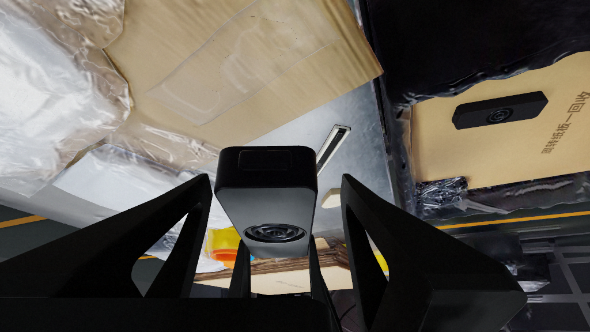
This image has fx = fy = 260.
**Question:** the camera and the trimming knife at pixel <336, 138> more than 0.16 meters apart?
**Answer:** Yes.

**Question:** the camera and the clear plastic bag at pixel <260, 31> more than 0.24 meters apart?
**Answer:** No.

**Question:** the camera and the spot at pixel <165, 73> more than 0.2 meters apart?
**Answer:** Yes.

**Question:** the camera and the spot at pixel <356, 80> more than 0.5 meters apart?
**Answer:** No.

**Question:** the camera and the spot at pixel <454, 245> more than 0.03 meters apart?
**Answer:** Yes.

